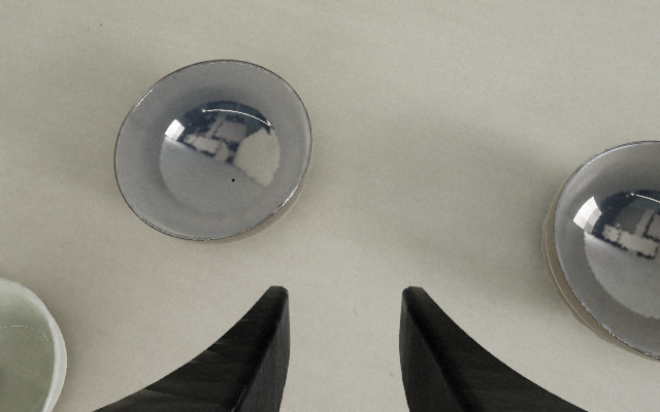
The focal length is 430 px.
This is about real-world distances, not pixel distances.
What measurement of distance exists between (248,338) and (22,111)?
434mm

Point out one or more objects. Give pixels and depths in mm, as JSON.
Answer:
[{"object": "grey bowl", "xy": [211, 117], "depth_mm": 361}]

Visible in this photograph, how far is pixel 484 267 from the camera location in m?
0.335

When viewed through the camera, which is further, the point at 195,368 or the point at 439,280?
the point at 439,280

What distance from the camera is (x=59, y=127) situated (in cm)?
39.9

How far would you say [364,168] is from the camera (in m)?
0.367

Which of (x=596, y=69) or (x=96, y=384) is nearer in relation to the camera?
(x=96, y=384)

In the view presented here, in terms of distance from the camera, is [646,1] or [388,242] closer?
[388,242]

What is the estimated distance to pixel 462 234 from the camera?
0.344 m

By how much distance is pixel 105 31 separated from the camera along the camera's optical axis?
432 mm

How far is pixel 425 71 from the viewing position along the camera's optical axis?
0.394m

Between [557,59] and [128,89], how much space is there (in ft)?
1.306

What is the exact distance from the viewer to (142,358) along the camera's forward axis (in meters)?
0.328

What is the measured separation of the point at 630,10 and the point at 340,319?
0.390 meters

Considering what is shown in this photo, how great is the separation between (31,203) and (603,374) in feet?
1.562

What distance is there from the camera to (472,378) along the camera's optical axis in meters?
0.077

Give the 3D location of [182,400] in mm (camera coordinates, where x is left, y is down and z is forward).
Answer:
(23, 30, 67)

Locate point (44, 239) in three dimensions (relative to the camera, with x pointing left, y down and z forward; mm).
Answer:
(241, 28, 364)
